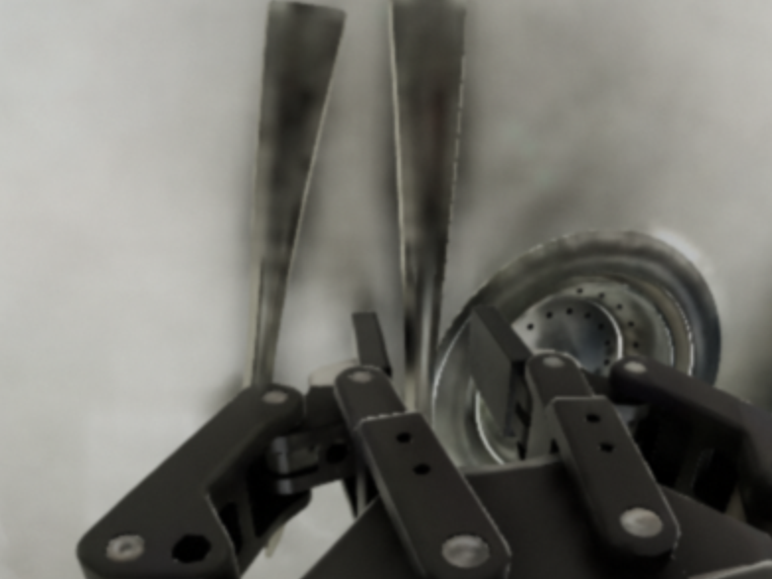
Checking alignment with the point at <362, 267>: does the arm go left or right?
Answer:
left
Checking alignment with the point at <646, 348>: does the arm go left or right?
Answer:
right
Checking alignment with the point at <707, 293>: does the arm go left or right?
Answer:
right
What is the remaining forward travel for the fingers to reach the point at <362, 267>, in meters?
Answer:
approximately 0.005 meters
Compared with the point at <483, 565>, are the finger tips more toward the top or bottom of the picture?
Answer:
top
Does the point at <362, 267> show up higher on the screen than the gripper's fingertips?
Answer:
yes
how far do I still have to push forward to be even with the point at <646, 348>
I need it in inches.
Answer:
approximately 0.9 inches
